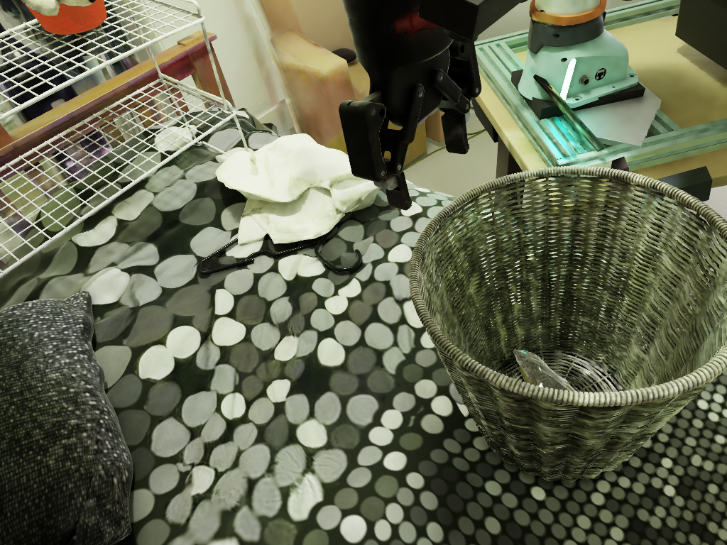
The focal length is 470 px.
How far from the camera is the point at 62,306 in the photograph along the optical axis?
76.4 centimetres

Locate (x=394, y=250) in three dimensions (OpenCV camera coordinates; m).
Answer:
(0.053, -0.038, 0.803)

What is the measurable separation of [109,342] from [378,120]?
63.6cm

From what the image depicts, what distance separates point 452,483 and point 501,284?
0.24 metres

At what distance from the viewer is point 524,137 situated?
0.96m

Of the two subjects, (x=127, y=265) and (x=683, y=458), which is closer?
(x=683, y=458)

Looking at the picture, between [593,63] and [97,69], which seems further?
[593,63]

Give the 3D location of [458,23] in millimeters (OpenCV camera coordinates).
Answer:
(50, -131, 247)

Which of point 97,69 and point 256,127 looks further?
point 256,127

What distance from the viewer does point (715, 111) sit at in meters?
0.92

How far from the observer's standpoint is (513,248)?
0.56 metres

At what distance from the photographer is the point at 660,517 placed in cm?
50.4

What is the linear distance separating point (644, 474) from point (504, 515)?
16.8 cm

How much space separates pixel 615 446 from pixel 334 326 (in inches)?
16.44

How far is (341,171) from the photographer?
32.87 inches

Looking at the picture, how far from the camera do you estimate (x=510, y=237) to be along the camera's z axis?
547mm

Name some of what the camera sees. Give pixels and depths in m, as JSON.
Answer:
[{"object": "white wire shelf rack", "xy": [15, 264], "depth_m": 0.714}, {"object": "black hanger", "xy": [207, 268], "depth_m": 0.852}, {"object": "white cloth", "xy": [304, 194], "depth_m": 0.873}, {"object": "wicker basket", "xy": [610, 433], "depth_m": 0.384}]

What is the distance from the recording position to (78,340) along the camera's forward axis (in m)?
0.69
